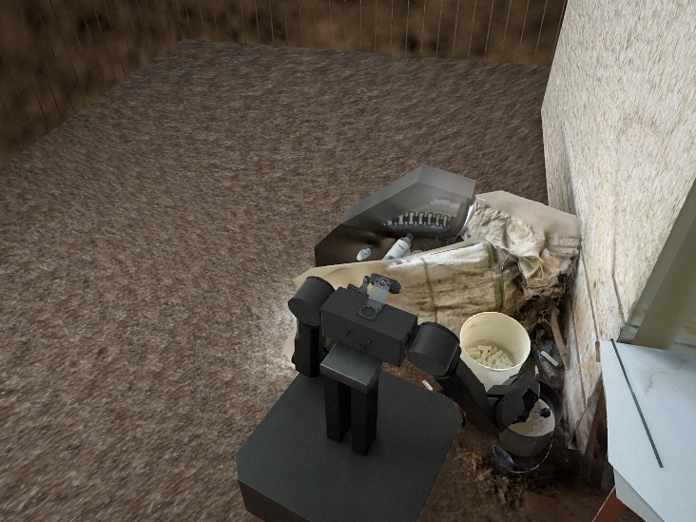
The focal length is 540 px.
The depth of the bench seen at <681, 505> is 1.24 m.
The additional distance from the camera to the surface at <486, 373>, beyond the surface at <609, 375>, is 0.43 m.
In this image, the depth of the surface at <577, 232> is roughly 2.31 m.
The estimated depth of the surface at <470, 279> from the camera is 2.24 m.
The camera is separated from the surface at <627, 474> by 1.30 m.
